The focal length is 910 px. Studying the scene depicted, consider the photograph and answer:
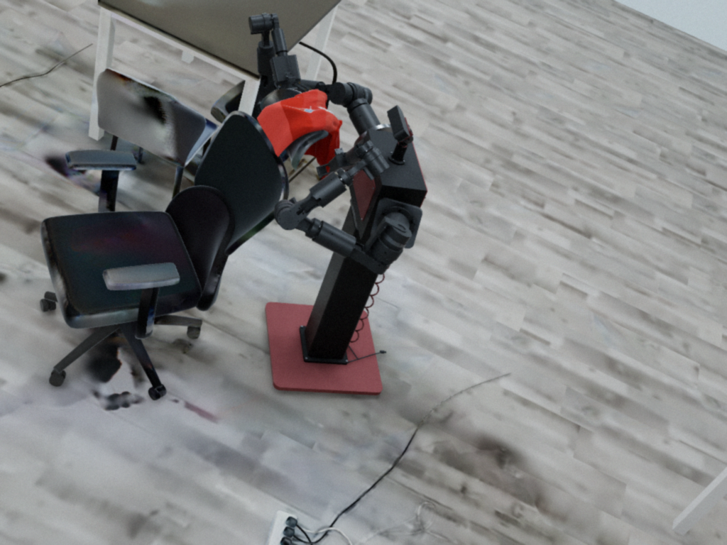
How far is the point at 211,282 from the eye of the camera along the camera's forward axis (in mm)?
3277

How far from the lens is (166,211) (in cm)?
357.6

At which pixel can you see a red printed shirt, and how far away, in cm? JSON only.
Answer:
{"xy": [282, 119], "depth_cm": 313.8}

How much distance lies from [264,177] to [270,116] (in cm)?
22.5

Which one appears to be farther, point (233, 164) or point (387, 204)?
point (233, 164)

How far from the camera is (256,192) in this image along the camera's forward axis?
3261mm

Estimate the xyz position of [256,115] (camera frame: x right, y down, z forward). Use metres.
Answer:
(-0.504, -0.741, 4.302)

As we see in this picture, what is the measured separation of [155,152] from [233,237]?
775mm

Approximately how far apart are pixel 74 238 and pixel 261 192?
716mm

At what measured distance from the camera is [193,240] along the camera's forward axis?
351.8 centimetres

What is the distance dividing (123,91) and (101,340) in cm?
97.8

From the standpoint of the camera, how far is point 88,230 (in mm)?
3369

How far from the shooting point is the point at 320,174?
9.939 feet

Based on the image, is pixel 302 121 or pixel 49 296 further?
pixel 49 296

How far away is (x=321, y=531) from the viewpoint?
3.302 meters

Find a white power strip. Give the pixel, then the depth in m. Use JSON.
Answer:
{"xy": [280, 528], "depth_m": 3.243}

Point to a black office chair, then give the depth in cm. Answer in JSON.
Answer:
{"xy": [97, 263], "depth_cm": 327.2}

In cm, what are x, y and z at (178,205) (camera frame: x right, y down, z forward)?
(-71.5, -26.0, 352.9)

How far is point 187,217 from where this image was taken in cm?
352.6

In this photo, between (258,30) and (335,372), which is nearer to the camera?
(258,30)
